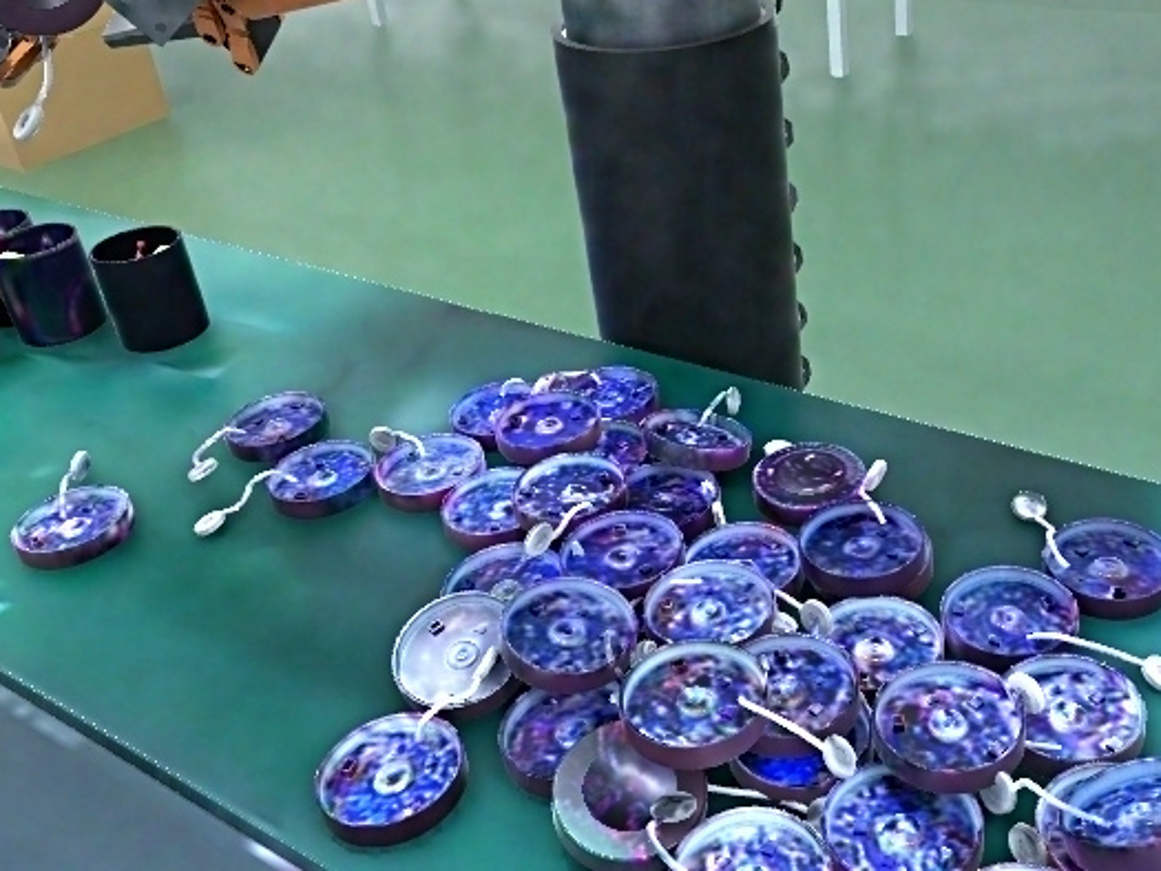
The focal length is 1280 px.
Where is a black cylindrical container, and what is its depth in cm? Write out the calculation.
Pixel: (136, 295)
Edges: (129, 229), (169, 349)
Apparent size = sqrt((169 - 129)^2 + (349 - 229)^2) = 126 px
Real size: about 9.3 cm
Distance from the camera = focal length * real size / apparent size = 1280 * 9.3 / 126 = 94.5 cm
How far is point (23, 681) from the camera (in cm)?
61.6
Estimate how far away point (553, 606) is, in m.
0.588
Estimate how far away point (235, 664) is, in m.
0.613
